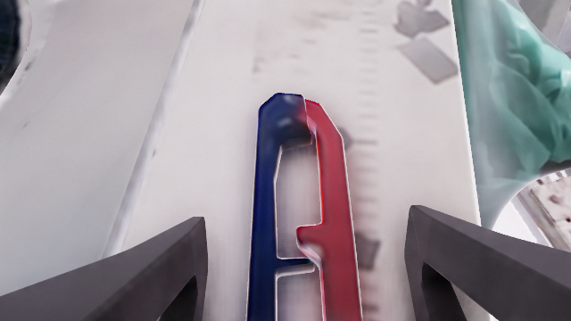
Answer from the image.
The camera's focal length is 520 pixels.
1. Across and up/down, how far is the surface at (256, 200) from where the TCP is pointing, in mm? Count right and up as positive.
-12, 1
2. Would the gripper have to move left or right to meet the surface at (532, 88)?
right
3. Looking at the gripper, is the surface at (483, 101) off to its left or its right?
right
4. How far ahead along the tool axis is the surface at (532, 88) from the TCP, in mm?
225
5. Along the approach direction, how far must the gripper still advance to reach the surface at (256, 200), in mm?
15
6. Estimate how much forward motion is left before the fingertips draw even with the surface at (483, 101). Answer in mm.
166
